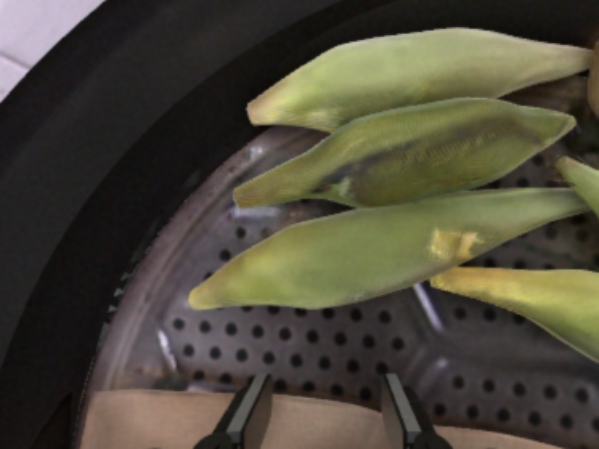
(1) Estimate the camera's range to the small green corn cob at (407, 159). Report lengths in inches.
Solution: 3.9 inches.
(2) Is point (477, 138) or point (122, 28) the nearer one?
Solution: Point (477, 138).
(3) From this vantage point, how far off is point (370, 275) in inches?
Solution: 4.0 inches.
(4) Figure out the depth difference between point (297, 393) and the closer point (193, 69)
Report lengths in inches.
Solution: 0.8 inches.
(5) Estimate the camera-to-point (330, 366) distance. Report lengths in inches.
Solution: 5.7 inches.
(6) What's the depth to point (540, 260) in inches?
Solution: 4.8 inches.
